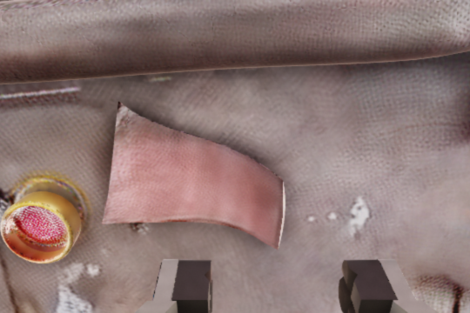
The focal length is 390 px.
Input: Could you estimate how far the small yellow bottle cap is from the camera (centimeters)? A rough figure will do. Return JSON.
Output: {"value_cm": 18}
Input: Looking at the picture, what's the actual width of the small yellow bottle cap (centimeters)? A rough figure will do. Return JSON.
Output: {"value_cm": 3}
